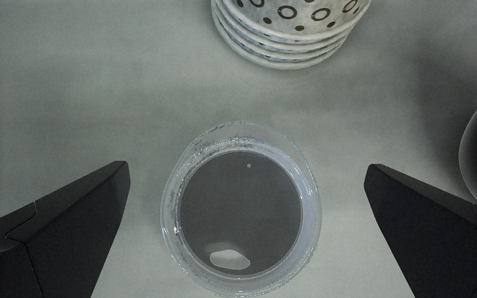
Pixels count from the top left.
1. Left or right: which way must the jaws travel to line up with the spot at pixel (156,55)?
left
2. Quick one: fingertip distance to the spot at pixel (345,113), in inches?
4
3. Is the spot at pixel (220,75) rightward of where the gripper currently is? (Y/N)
N
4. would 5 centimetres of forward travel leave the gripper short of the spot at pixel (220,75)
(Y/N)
Y
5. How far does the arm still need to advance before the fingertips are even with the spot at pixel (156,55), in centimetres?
10
